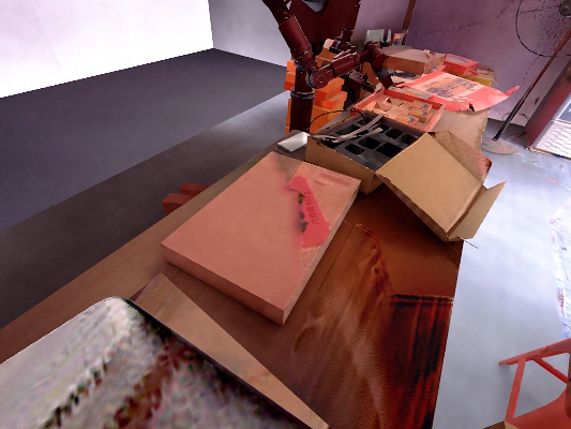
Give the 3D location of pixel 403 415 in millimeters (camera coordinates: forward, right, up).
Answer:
(443, 192, -326)

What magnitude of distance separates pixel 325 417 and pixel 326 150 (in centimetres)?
69.9

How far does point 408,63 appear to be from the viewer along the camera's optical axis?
2.219 meters

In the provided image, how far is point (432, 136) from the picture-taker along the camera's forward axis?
97.4 centimetres

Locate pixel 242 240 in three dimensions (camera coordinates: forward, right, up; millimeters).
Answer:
(618, -94, -59)

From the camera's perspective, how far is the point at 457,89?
5.111ft

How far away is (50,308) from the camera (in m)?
0.548

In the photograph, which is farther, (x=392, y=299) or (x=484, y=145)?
(x=484, y=145)

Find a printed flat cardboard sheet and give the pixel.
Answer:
[455,95]

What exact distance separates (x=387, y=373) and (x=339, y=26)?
1469mm

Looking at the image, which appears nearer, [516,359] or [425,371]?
[425,371]

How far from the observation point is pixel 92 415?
238 millimetres

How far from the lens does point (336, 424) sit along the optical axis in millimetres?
432

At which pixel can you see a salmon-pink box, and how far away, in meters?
[285,198], 0.731 meters

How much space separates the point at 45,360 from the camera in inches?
10.53

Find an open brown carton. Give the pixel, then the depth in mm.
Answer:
[444, 161], 922 mm

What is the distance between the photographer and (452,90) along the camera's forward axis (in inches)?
60.95

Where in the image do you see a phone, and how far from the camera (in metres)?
(288, 146), 1.031 metres

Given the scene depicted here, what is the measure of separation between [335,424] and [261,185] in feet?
1.808

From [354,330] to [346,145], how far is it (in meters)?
0.616

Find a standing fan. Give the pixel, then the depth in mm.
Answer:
[487,144], 2659 mm

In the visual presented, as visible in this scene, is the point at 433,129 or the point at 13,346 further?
the point at 433,129
